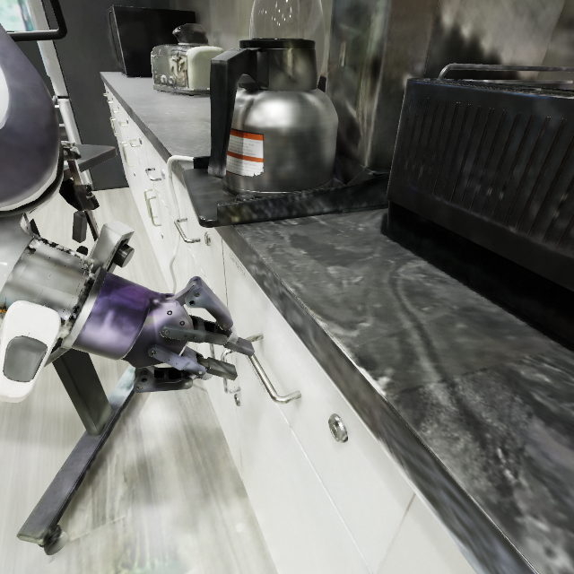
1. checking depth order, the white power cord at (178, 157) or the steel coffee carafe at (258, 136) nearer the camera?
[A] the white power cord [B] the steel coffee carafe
[B] the steel coffee carafe
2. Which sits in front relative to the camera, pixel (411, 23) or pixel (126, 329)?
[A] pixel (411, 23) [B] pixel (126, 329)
[B] pixel (126, 329)
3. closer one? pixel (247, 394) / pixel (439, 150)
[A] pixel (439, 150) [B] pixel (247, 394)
[A] pixel (439, 150)
